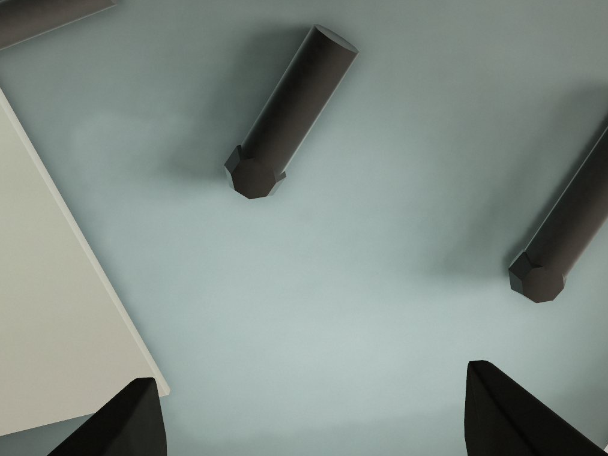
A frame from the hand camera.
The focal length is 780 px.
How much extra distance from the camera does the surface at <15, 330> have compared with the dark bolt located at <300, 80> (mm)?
58
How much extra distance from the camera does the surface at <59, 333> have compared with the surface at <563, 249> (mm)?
39
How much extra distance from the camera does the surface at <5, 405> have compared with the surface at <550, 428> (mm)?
215
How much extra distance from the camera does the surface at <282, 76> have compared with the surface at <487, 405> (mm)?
134
